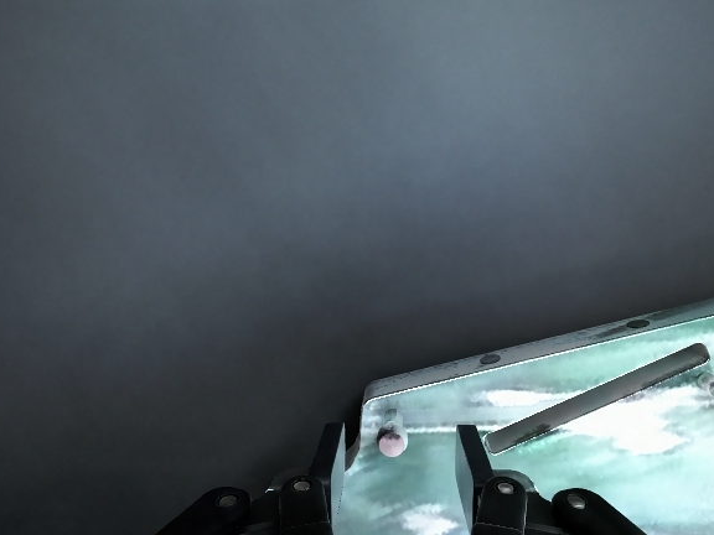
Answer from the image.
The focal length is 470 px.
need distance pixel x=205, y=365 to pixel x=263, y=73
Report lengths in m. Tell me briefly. Looks like 0.135 m.
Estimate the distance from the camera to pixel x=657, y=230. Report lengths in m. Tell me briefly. Roughly 0.199 m.
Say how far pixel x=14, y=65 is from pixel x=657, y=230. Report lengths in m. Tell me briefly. About 0.290 m apart.
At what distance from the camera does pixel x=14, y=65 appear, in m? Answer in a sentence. I'd estimate 0.217 m.
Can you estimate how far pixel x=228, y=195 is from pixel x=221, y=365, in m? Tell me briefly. About 0.079 m apart.
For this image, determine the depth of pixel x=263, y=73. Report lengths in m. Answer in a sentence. That's 0.207 m.
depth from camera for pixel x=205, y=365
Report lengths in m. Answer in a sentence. Pixel x=205, y=365 sits about 0.228 m away.
